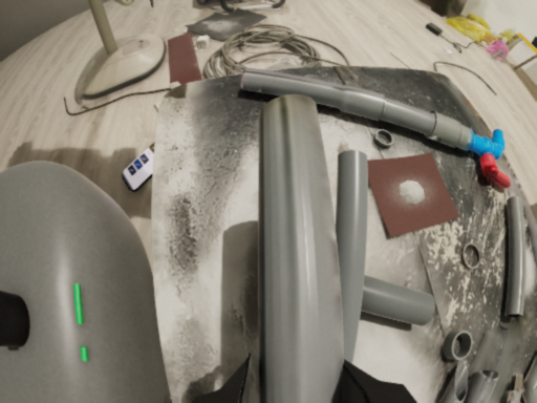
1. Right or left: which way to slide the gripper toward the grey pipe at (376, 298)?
Right, judging by the image.
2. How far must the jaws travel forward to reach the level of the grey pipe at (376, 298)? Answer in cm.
Approximately 7.4 cm.
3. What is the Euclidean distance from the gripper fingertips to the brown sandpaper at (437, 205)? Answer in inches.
Distance is 8.5 in.
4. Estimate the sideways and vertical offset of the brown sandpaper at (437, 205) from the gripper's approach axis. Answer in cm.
It's 16.1 cm right and 5.7 cm up.
